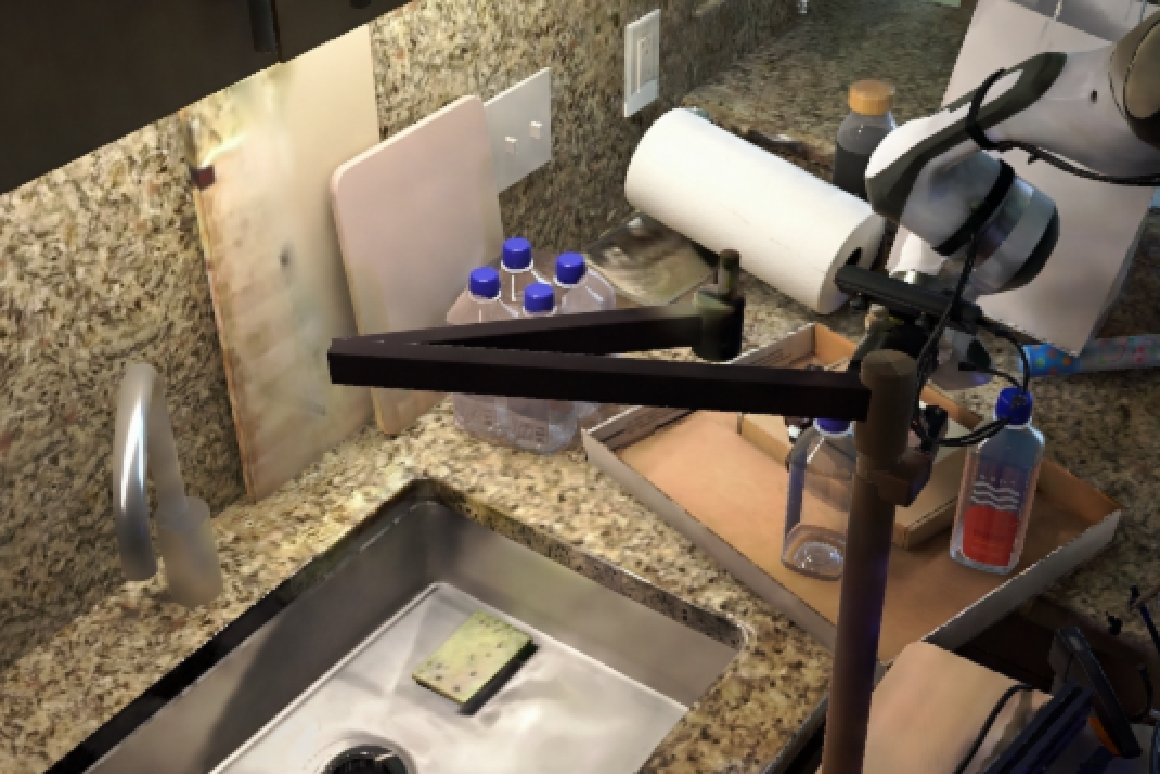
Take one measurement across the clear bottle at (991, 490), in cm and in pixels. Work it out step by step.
True size: about 6.1 cm
Opposite edges: (960, 484), (1031, 498)
Apparent size = sqrt((1031 - 960)^2 + (498 - 484)^2) = 72 px
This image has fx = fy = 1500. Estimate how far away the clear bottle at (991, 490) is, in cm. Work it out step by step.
Depth = focal length * true size / apparent size = 1500 * 6.1 / 72 = 127.1 cm
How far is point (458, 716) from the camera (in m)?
1.427
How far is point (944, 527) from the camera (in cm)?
141.8
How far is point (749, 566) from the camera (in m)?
1.339
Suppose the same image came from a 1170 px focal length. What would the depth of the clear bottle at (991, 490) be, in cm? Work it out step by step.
Depth = focal length * true size / apparent size = 1170 * 6.1 / 72 = 99.1 cm
